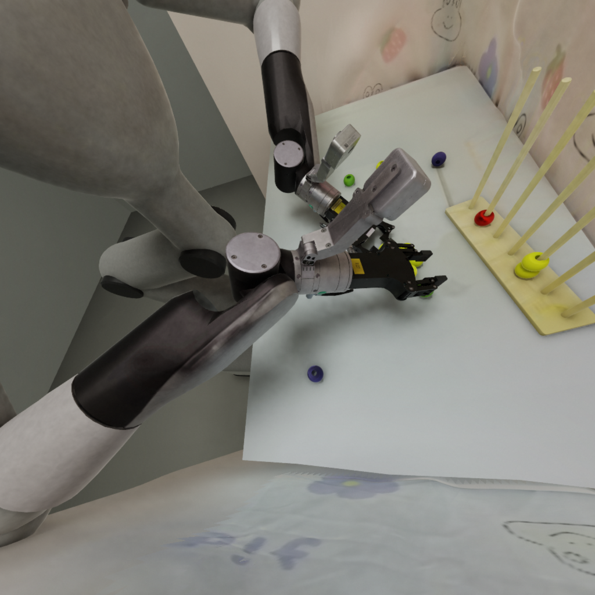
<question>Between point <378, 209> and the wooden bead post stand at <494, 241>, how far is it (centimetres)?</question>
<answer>Roughly 34.5 cm</answer>
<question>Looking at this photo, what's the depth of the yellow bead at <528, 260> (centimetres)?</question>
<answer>Roughly 32.6 cm</answer>
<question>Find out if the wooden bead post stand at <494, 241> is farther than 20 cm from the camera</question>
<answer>Yes</answer>
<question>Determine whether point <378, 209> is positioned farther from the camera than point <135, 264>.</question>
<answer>No</answer>
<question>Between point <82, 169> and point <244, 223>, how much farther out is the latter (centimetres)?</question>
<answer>Roughly 152.1 cm</answer>
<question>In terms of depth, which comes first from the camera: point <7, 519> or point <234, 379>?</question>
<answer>Point <7, 519></answer>
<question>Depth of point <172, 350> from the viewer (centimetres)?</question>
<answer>Roughly 20.2 cm</answer>
